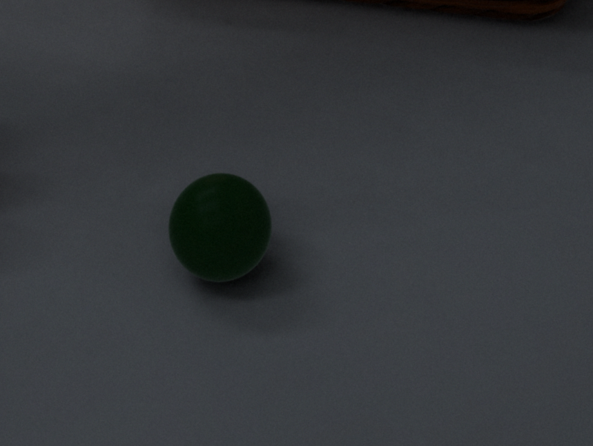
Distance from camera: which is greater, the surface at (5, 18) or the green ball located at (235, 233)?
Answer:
The surface at (5, 18)
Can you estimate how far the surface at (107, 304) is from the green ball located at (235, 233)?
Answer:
2.4 inches
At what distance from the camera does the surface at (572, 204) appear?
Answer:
20.7 inches
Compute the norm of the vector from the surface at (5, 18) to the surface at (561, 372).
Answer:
14.8 inches
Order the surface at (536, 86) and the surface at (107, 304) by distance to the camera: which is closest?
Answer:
The surface at (107, 304)
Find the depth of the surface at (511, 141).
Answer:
22.1 inches
